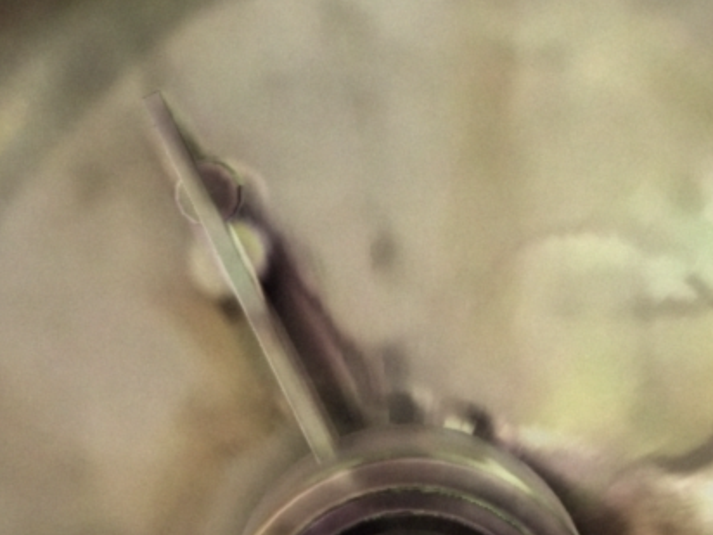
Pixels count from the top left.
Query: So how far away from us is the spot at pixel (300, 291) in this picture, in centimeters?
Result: 13.5 cm
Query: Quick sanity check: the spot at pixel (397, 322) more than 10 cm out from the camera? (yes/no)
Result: Yes
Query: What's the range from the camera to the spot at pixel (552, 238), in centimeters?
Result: 13.3 cm
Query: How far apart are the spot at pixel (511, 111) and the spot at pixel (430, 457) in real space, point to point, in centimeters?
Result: 3.6 cm
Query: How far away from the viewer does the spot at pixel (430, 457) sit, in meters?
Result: 0.124 m
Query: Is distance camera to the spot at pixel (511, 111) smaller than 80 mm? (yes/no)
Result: No
